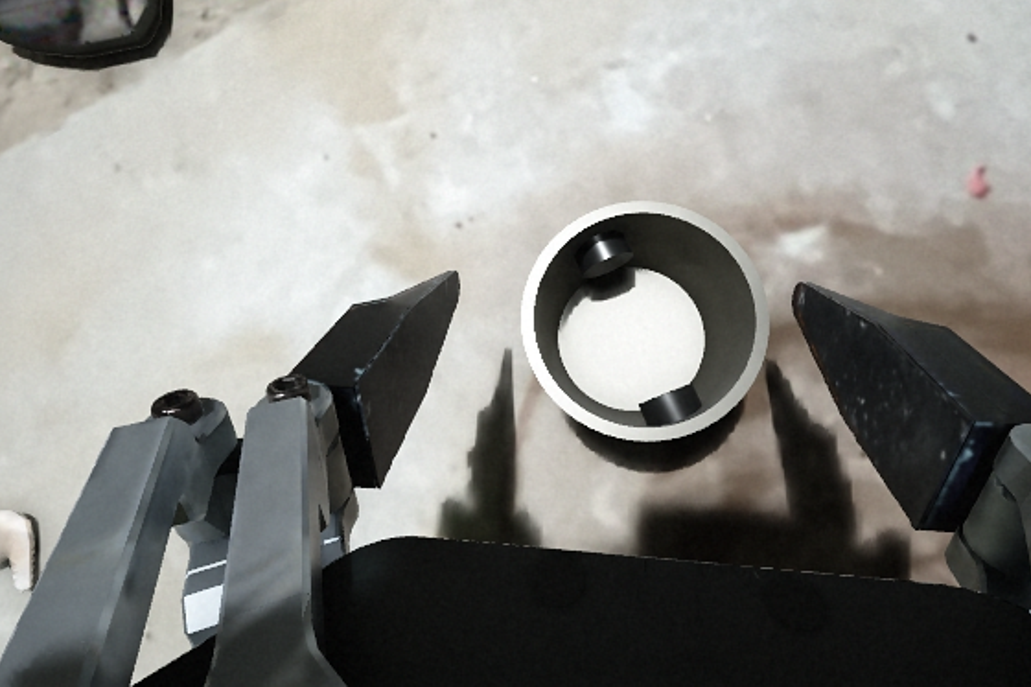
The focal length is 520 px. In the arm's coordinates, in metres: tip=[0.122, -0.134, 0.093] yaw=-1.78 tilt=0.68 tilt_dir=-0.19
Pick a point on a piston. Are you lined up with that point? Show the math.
Piston: pixel (658, 334)
Spot straight below the gripper: (612, 307)
Error right in the image ~ 0.015 m
Error up in the image ~ -0.008 m
Image right, in the arm's axes = (cos(yaw), sin(yaw)) = (cos(-1.78), sin(-1.78)) = (-0.208, -0.978)
Image up, in the arm's axes = (-sin(yaw), cos(yaw)) = (0.978, -0.208)
Move = error right * image right + error up * image up = 0.015 * (-0.208, -0.978) + (-0.008) * (0.978, -0.208) = (-0.011, -0.013) m
Target = tip + move = (0.122, -0.134) + (-0.011, -0.013) = (0.111, -0.147) m
Distance to move = sqrt((-0.011)**2 + (-0.013)**2) = 0.017 m
Lined up (within 0.02 m)? 0.017 < 0.02, so yes
